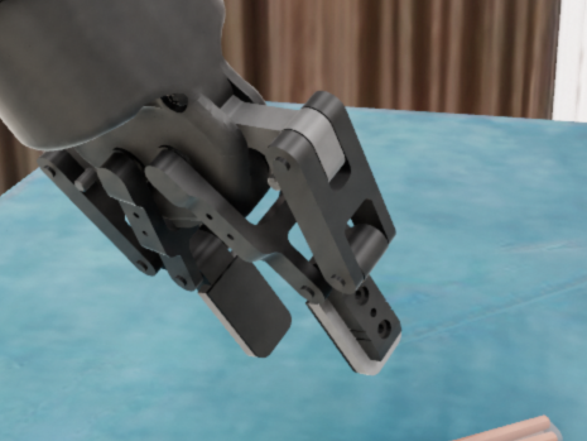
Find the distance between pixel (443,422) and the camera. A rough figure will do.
55 cm.
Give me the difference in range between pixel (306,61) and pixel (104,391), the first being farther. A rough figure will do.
59 cm.
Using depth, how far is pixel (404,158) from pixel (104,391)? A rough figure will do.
39 cm.
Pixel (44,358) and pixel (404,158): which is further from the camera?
Pixel (404,158).
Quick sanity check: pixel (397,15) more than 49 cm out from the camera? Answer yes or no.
Yes.
